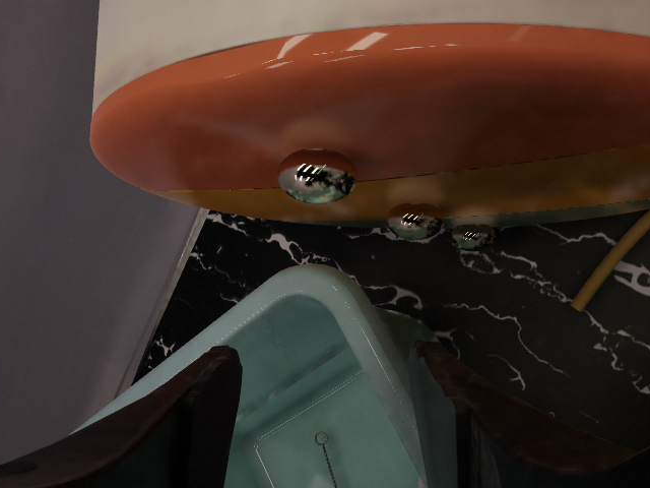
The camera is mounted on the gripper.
Compute the depth of the tan tube at 635,232 in camera coordinates.
302 millimetres

What's the distance from my viewpoint to the point at 556,86?
119 millimetres

Distance, the point at 556,86 to the tan tube at 635,232?
218 millimetres

